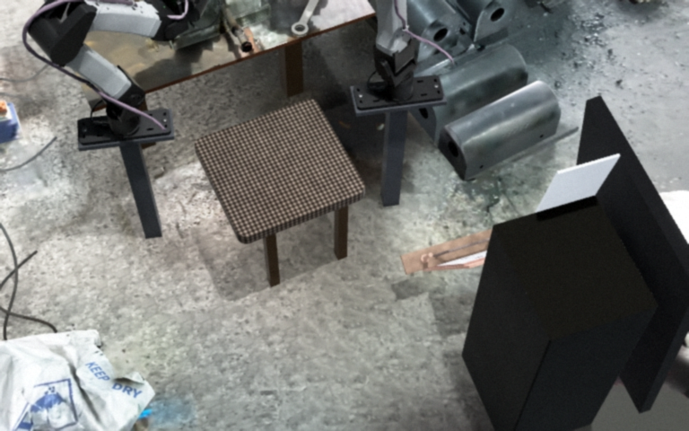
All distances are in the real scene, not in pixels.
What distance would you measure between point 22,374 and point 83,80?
0.651 m

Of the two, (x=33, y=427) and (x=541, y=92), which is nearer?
(x=33, y=427)

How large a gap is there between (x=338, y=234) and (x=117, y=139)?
0.582 meters

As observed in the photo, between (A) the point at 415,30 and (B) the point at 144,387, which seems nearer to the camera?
(B) the point at 144,387

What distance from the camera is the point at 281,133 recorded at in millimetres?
2415

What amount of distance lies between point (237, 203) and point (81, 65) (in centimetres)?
48.1

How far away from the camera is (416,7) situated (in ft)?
9.191

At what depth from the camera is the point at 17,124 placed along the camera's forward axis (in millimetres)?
2742

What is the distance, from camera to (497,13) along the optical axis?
9.544ft

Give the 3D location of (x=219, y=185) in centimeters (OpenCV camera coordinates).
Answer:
(-28.5, -6.8, 233.2)

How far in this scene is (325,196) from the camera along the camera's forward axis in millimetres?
2318

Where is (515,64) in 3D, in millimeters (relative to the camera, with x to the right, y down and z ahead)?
(466, -413, 2794)

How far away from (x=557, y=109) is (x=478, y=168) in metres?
0.264

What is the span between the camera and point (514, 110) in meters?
2.696

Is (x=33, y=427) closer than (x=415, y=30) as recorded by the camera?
Yes

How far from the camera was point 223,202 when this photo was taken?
2.306 metres

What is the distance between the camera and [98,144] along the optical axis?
7.398ft
